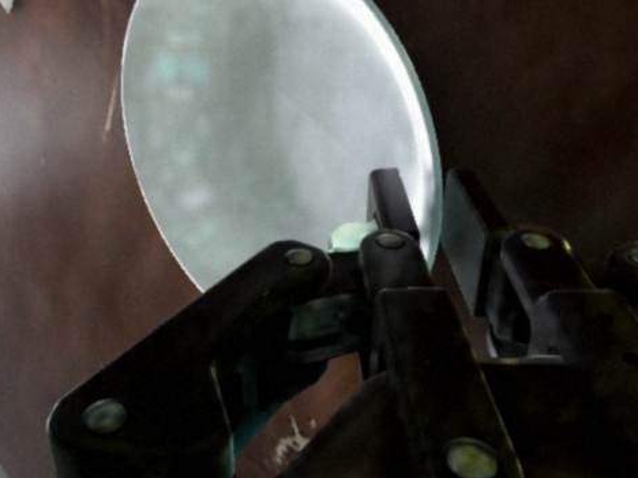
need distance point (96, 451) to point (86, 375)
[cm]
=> 39.7 cm
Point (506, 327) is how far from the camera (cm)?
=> 13.3 cm
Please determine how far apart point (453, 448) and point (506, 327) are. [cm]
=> 6.3 cm
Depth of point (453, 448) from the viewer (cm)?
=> 7.4 cm
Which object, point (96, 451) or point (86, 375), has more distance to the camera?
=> point (86, 375)
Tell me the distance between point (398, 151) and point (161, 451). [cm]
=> 13.8 cm
